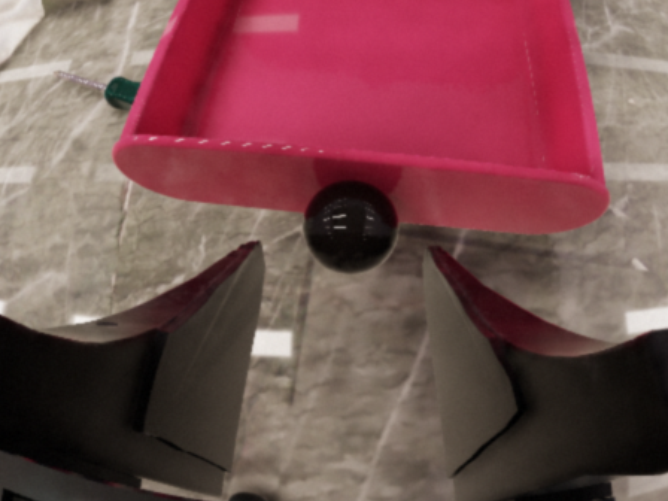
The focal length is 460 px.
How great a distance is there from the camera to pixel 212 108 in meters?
0.191

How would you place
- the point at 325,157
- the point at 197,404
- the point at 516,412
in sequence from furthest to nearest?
1. the point at 325,157
2. the point at 197,404
3. the point at 516,412

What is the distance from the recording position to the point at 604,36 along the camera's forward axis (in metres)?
0.283

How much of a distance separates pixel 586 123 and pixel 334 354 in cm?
15.7

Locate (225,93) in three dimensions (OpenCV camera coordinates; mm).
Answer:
(-49, -68, 193)

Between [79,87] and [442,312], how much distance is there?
0.307 metres

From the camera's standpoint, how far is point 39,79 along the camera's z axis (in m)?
0.298

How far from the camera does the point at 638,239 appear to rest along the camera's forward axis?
235 millimetres

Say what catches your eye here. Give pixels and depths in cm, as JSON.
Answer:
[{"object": "long green screwdriver", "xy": [120, 94], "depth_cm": 26.3}]

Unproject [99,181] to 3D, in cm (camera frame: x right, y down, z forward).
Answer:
(-14.9, -4.0, 26.6)

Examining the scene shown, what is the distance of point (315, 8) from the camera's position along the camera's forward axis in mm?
206

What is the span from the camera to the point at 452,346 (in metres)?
0.108

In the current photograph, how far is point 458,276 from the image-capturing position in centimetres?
11.4

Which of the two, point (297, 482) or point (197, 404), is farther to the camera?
point (297, 482)

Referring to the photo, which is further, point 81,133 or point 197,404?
point 81,133

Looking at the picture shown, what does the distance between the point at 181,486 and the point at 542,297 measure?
7.97 inches

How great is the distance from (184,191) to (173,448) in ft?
0.362

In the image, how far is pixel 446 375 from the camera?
11.6 cm
